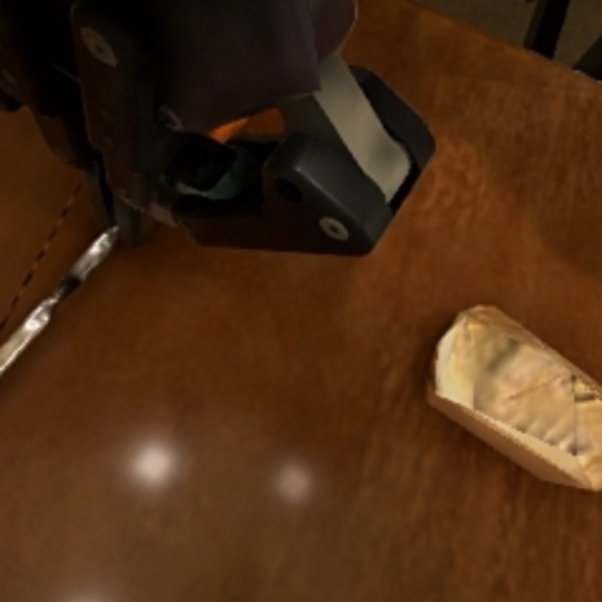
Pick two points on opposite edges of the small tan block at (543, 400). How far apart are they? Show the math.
Real size ≈ 3.6 cm
Edges: (504, 455), (571, 362)
Size in pixels = √((571 - 504)² + (455 - 362)²) = 115 px
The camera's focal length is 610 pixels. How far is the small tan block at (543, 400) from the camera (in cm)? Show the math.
Depth = focal length · real size / size in pixels = 610 · 3.6 / 115 = 19.1 cm
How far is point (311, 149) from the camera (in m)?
0.099
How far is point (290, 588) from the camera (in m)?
0.171
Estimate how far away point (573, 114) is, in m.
0.261
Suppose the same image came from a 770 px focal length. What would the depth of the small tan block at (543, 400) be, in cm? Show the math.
Depth = focal length · real size / size in pixels = 770 · 3.6 / 115 = 24.1 cm
